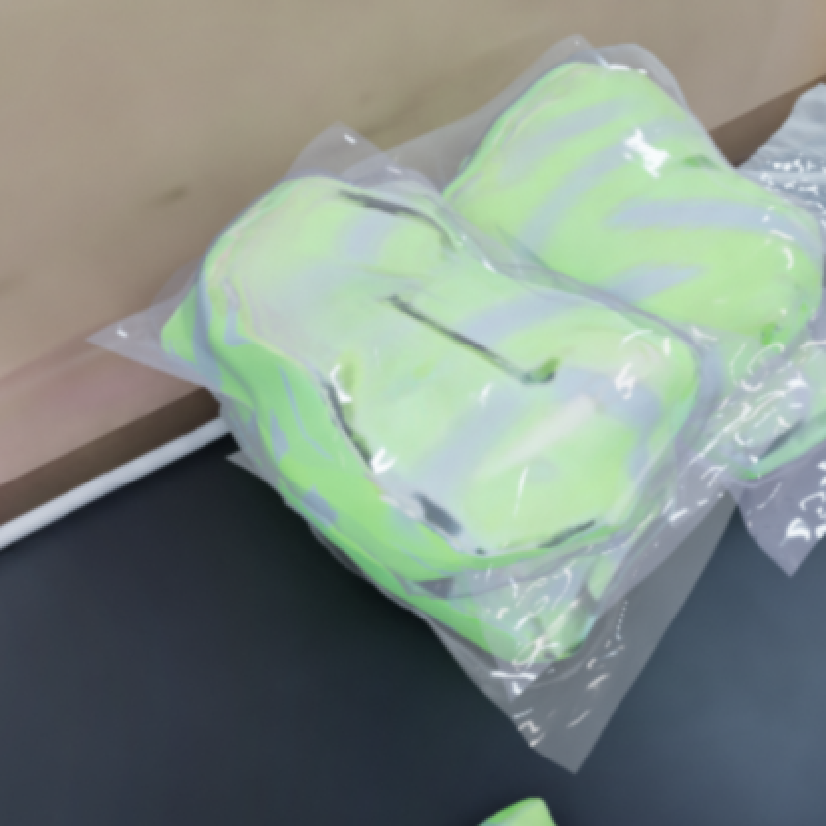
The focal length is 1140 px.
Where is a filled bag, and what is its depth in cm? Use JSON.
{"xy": [483, 447], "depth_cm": 27.5}
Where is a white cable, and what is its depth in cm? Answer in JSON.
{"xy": [165, 451], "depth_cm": 37.4}
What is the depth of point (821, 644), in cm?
35.3
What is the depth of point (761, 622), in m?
0.36
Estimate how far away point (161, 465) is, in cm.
37.5
